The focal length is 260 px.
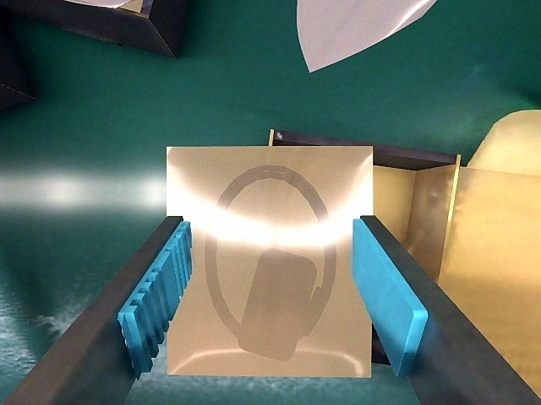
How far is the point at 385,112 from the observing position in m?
0.16

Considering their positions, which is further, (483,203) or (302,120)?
(302,120)

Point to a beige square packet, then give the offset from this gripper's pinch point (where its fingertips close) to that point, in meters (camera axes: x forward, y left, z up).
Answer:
(249, 234), offset (-0.006, 0.008, 0.004)

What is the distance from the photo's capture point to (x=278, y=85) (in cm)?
15.6

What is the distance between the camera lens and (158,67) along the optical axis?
156 mm

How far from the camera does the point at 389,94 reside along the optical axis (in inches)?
6.13

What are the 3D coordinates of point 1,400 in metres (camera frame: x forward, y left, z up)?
(0.161, 0.165, -0.122)

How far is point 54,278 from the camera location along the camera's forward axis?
0.521 ft

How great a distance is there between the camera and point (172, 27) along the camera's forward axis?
0.465 feet

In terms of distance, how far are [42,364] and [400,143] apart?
17.3 cm

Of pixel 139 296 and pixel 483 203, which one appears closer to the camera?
pixel 139 296

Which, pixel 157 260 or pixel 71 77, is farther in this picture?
pixel 71 77

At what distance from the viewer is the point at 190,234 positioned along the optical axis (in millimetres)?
99

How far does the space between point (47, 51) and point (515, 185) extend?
0.26 m

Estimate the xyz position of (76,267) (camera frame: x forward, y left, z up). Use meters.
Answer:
(0.159, 0.118, -0.040)

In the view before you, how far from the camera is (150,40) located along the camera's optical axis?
0.460 feet

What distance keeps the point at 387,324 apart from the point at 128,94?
0.572ft

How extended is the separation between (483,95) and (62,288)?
0.28 m
